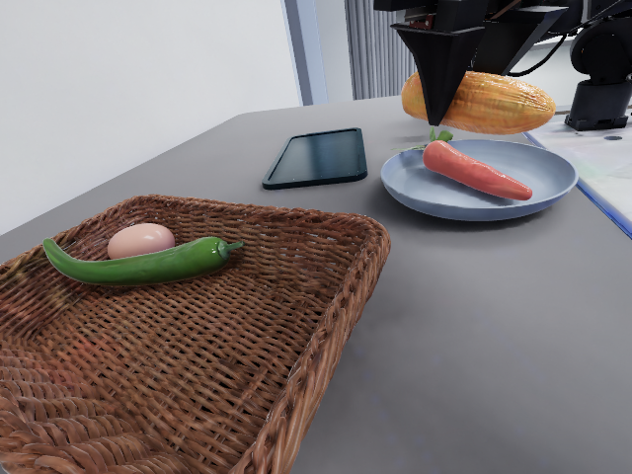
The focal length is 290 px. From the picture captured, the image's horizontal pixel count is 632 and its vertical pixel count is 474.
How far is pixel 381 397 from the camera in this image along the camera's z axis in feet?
0.55

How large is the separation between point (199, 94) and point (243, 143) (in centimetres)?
31.4

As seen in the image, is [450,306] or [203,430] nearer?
[203,430]

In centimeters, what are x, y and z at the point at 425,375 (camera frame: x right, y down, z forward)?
(6.5, 8.3, 17.3)

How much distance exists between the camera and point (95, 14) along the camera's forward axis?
58.0 centimetres

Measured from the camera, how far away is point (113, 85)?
616mm

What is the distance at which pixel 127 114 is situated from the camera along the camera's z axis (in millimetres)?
649

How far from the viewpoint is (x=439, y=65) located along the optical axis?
0.727 feet

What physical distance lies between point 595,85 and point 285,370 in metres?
0.55

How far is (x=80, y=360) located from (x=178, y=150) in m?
0.64

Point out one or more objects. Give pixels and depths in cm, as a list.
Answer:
- green chili pepper (163, 268): 24.5 cm
- yellow vegetable (523, 101): 19.8 cm
- red produce (504, 186): 29.5 cm

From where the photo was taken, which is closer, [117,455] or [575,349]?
[117,455]

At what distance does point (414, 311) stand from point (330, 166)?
0.31 metres

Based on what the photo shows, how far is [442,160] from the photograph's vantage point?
13.77 inches

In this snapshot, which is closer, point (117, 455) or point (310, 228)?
point (117, 455)

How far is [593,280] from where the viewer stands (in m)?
0.21

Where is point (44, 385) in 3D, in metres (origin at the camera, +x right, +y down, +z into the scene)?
(-0.152, 0.083, 0.163)

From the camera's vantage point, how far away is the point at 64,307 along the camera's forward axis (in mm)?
254
